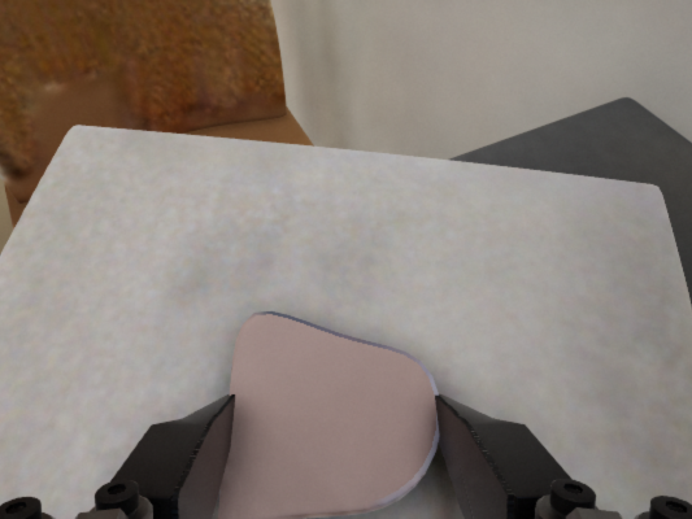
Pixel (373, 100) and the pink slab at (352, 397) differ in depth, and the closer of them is the pink slab at (352, 397).
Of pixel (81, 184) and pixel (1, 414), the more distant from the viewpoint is pixel (81, 184).
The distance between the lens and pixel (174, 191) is 0.187 m.
